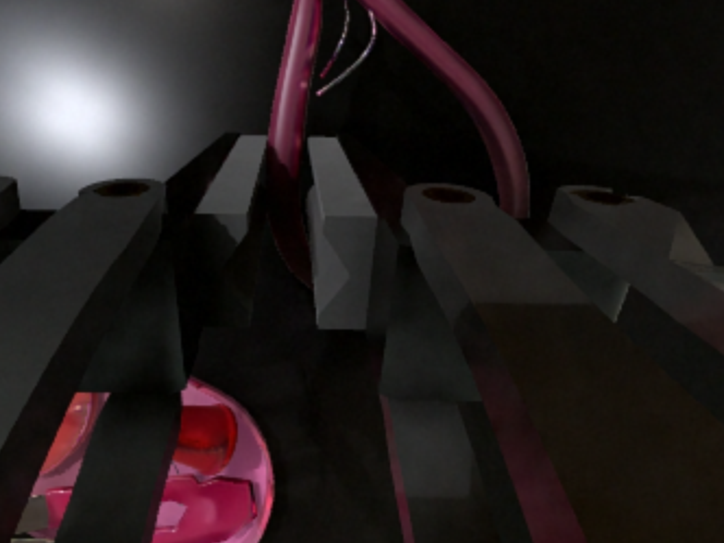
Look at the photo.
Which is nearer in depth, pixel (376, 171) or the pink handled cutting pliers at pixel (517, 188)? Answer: Pixel (376, 171)
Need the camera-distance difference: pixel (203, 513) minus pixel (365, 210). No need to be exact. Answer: Roughly 3 inches
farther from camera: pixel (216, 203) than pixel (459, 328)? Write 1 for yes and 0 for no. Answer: 1
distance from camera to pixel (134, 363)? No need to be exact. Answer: Roughly 2 inches
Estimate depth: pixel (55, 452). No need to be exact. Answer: Roughly 5 inches
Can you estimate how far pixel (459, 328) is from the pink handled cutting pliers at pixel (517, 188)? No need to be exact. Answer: Roughly 4 inches
